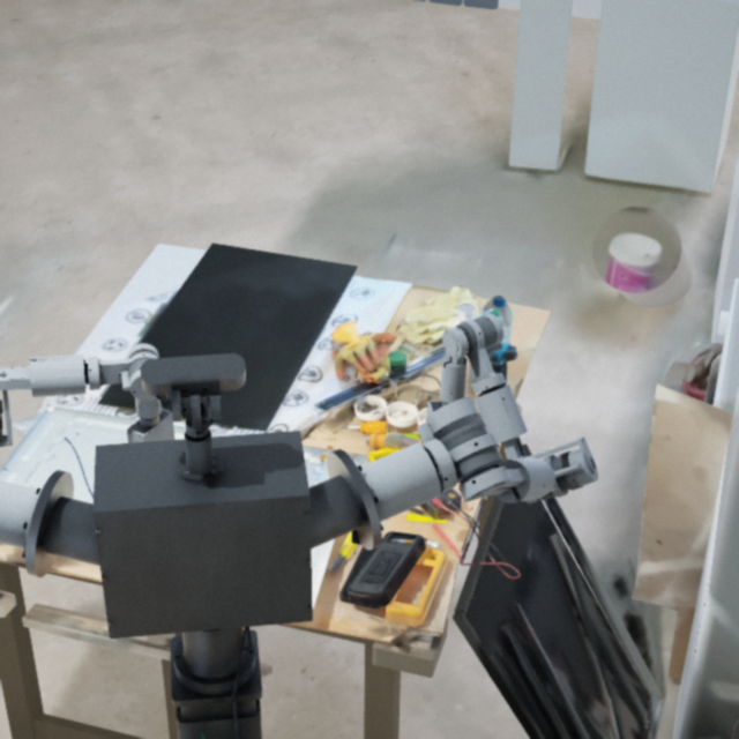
Which is the more distant of the yellow-orange holster at (437, 559) and pixel (240, 460)? Answer in a sentence.
The yellow-orange holster at (437, 559) is further.
Length of the straight line joining pixel (576, 613) and the yellow-orange holster at (437, 559)? Tell me briefly.
0.76 m or so.
pixel (576, 613) further from lens than pixel (184, 483)
True or false?
True.
Now find how far pixel (193, 337) is from pixel (229, 386). Tell me briefly.
1.40 m or so.
Which is farther away in this picture, pixel (57, 493) or pixel (641, 575)? Answer in a sentence.
Pixel (641, 575) is further.
